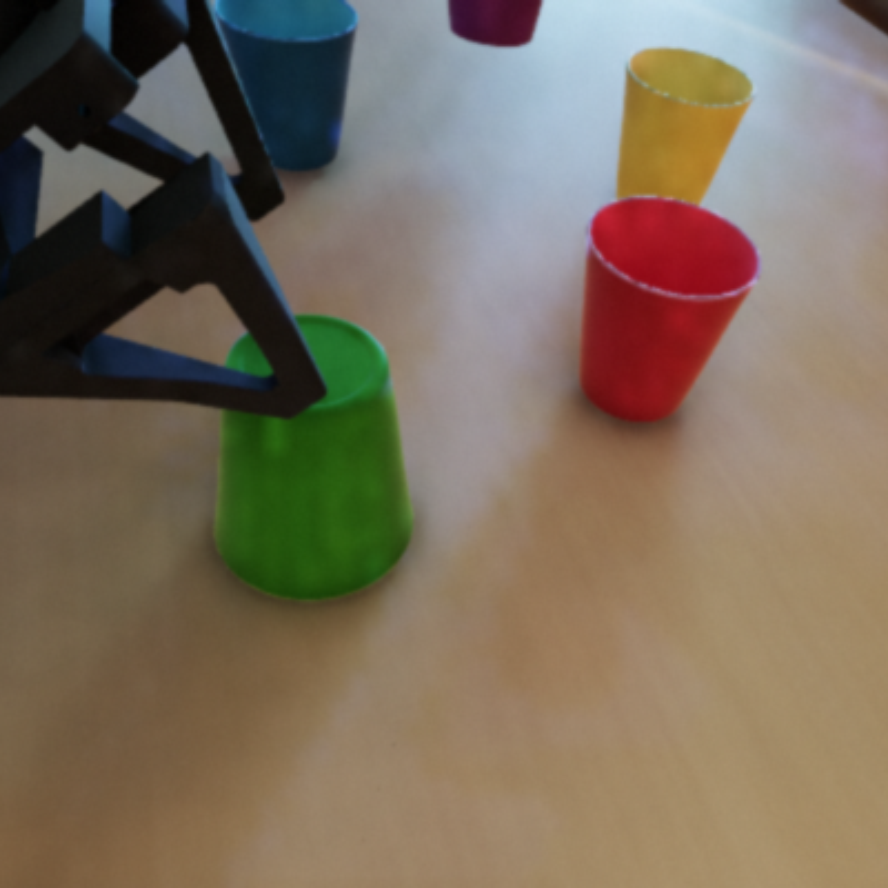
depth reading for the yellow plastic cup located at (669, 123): 48 cm
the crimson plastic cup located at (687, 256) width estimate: 7 cm
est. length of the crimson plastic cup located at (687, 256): 10 cm
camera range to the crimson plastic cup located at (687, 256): 41 cm
